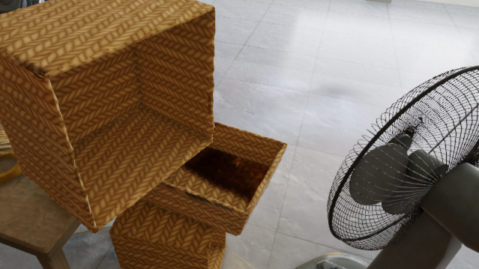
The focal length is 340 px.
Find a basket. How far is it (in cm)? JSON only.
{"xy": [67, 69], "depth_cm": 43.0}
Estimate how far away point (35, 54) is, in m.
0.447
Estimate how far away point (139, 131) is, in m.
0.822
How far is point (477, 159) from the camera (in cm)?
61.6
